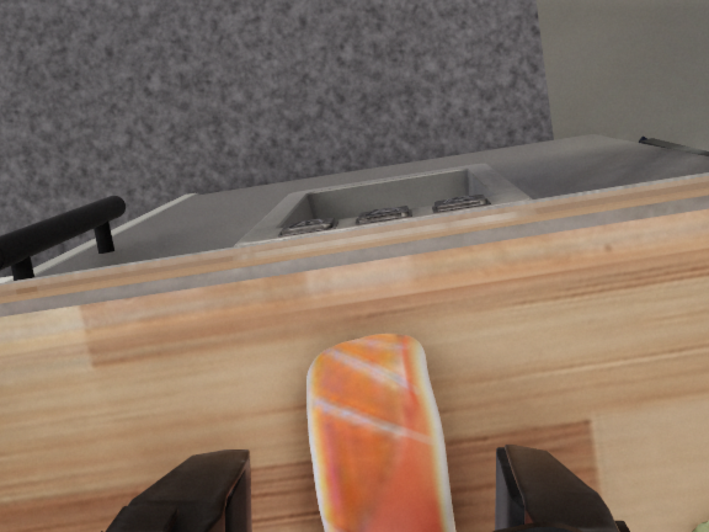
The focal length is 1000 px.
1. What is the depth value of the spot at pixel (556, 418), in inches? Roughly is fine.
Depth: 10 in.
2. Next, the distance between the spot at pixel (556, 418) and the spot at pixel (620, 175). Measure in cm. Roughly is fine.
Roughly 27 cm.
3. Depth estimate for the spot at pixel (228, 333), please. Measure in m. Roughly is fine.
Its depth is about 0.24 m.
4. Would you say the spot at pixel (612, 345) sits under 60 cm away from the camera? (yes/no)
yes
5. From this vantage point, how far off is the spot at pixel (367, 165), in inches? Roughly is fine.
33 in from the camera.
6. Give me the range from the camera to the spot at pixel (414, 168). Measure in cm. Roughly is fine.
The depth is 73 cm.
